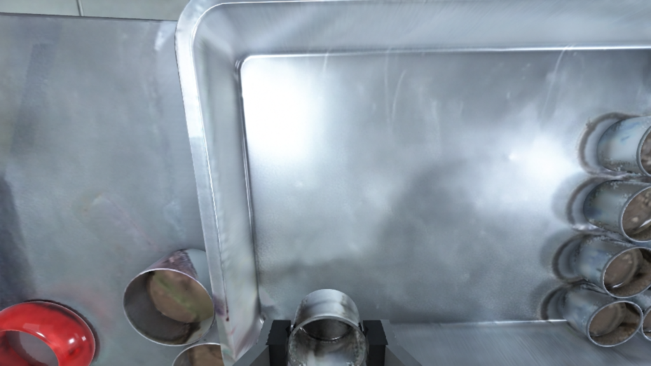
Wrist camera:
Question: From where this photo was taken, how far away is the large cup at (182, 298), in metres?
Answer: 0.172 metres

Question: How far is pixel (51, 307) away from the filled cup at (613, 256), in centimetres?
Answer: 43.6 centimetres

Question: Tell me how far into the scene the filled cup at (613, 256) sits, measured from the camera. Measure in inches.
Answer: 6.0 inches

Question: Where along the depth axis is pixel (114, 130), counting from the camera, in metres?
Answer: 0.153 metres

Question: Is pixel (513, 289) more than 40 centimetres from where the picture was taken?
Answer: no

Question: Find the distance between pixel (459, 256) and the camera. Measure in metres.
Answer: 0.177 metres

